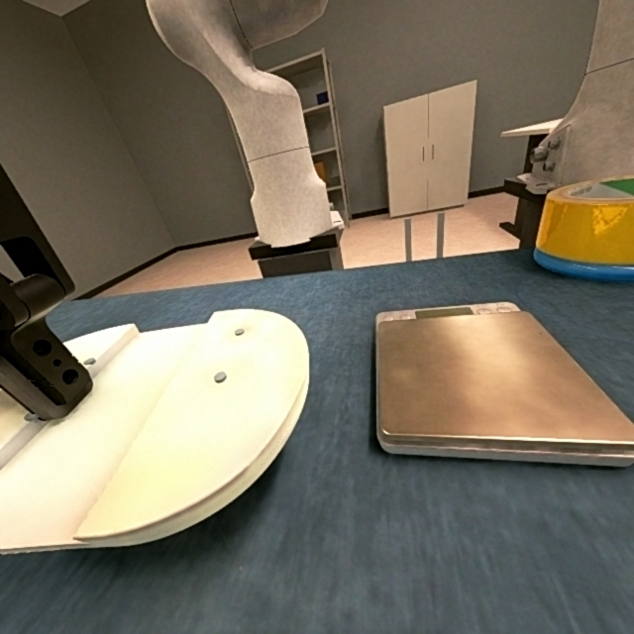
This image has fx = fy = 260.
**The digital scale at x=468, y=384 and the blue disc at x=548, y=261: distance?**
approx 19.9 cm

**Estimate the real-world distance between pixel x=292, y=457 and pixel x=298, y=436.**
Approximately 1.3 cm.

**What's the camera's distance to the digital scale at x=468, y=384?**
It's about 13.8 cm away.

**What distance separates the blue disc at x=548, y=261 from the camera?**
It's 24.6 cm away.

